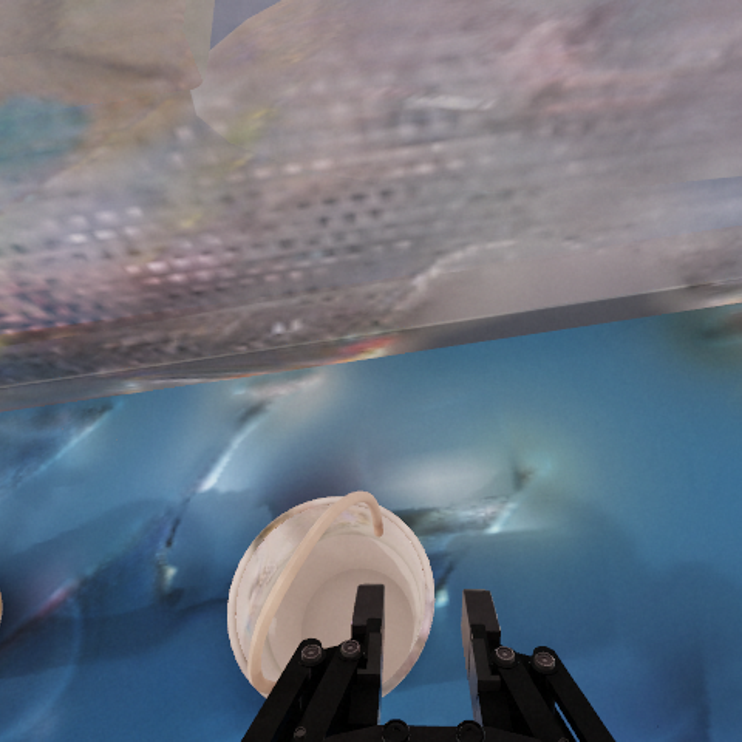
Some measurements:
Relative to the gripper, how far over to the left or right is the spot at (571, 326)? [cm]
8.7cm right
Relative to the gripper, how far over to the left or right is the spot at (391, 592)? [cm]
1.1cm left
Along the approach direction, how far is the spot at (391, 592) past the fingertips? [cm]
5.6cm
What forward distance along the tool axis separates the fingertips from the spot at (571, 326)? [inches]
6.3in
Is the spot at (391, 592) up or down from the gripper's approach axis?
down
